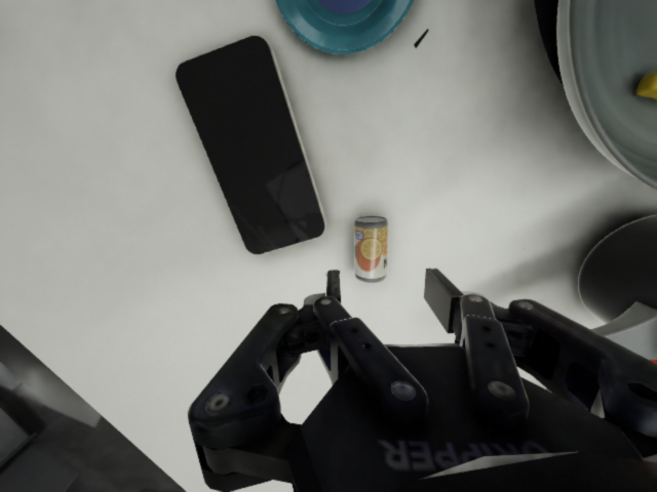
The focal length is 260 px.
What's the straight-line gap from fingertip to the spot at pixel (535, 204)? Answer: It's 6.4 inches.
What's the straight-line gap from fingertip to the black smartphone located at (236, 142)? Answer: It's 5.8 inches.
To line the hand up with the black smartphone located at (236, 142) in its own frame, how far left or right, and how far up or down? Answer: Move the gripper 4.1 inches to the left and 3.5 inches up.
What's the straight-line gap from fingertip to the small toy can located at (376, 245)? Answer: It's 1.7 inches.
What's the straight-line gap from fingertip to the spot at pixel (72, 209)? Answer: It's 10.7 inches.
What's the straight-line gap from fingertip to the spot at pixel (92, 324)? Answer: It's 11.6 inches.
